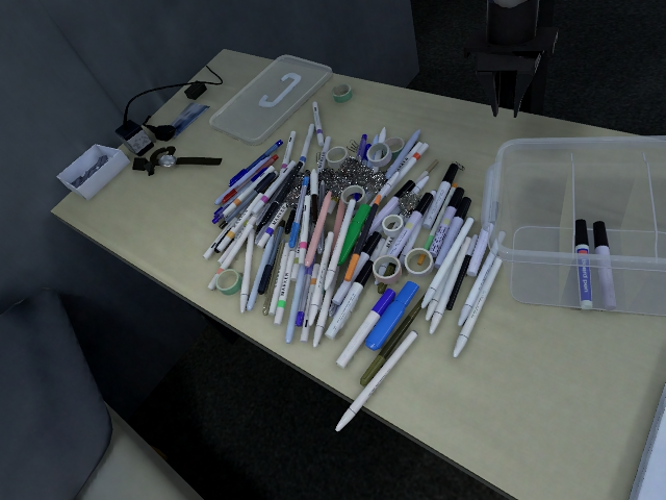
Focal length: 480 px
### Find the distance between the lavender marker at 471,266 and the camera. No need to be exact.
72cm

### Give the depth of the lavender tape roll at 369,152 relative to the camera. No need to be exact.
89cm

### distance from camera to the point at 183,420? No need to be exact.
155cm

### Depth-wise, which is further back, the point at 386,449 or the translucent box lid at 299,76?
The point at 386,449

